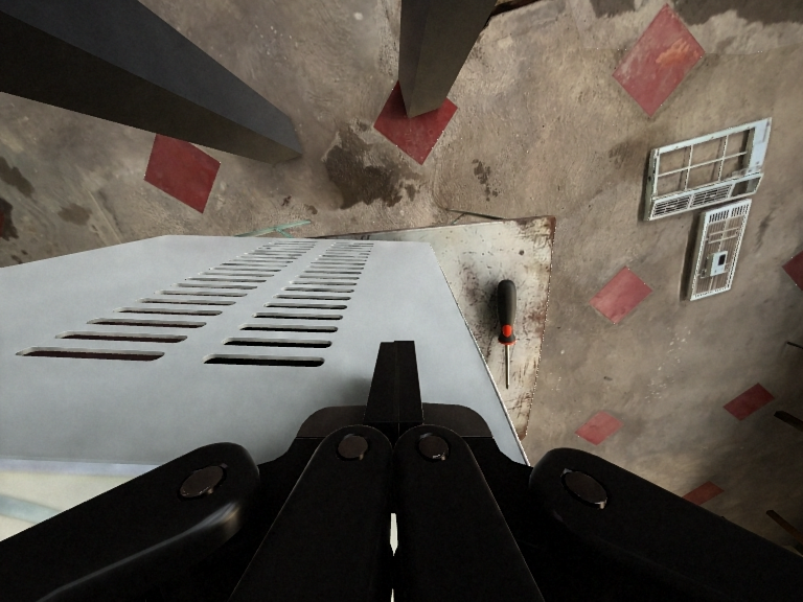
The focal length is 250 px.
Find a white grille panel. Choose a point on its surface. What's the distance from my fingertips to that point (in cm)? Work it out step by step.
Where the fingertips would meet: pixel (397, 373), depth ≈ 8.4 cm
White grille panel: pixel (712, 238), depth ≈ 116.4 cm
Forward = object depth - fingertip depth = 116.4 - 8.4 = 108.0 cm
Right of the fingertips ≈ 144.3 cm
Down from the fingertips ≈ -31.2 cm
Total distance = √(forward² + right² + down²) = √(108.0² + 144.3² + (-31.2)²) = 182.9 cm
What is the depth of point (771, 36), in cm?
91.3
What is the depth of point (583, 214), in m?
1.140
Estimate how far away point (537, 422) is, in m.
1.624
